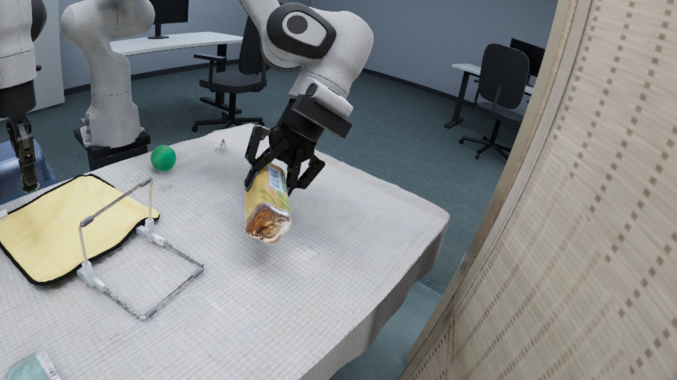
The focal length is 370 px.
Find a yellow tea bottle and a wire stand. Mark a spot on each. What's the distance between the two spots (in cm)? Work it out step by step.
Yellow tea bottle: pixel (267, 193), depth ~ 55.0 cm
Wire stand: pixel (86, 273), depth ~ 49.5 cm
Difference in the image plane ~ 30.0 cm
Depth difference = 55.0 - 49.5 = 5.5 cm
Total distance = sqrt(difference in the image plane**2 + depth difference**2) = sqrt(30.0**2 + 5.5**2) = 30.5 cm
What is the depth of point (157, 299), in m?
0.512
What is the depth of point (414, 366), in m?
0.857
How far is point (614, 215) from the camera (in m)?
0.350
